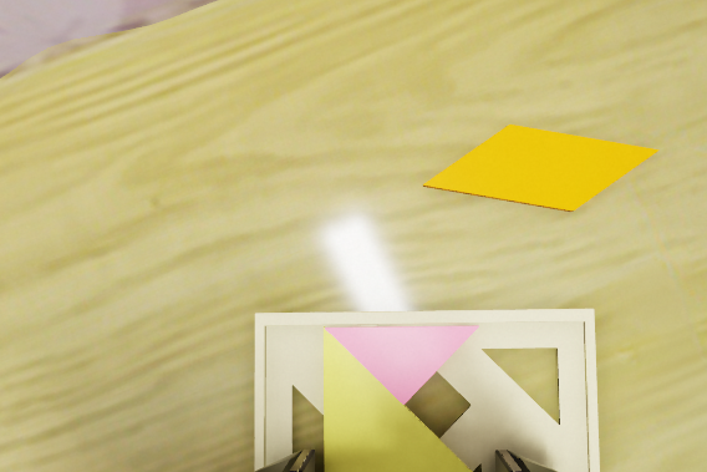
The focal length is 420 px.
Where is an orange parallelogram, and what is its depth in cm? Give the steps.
Location: (519, 174)
Edge pixels: (534, 205), (547, 130)
Apparent size = √((547 − 534)² + (205 − 130)²) = 76 px
Actual size ≈ 3.0 cm
Distance from the camera = focal length × actual size ÷ apparent size = 420 × 3.0 ÷ 76 = 16.6 cm
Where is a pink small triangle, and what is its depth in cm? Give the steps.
Location: (392, 360)
Edge pixels: (402, 326), (403, 404)
Apparent size = √((403 − 402)² + (404 − 326)²) = 78 px
Actual size ≈ 3.0 cm
Distance from the camera = focal length × actual size ÷ apparent size = 420 × 3.0 ÷ 78 = 16.2 cm
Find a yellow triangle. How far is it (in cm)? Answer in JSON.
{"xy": [395, 447], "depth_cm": 16.0}
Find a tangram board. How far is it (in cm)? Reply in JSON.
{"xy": [569, 440], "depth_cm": 16.3}
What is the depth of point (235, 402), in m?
0.17
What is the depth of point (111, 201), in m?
0.17
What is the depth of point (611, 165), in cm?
16.8
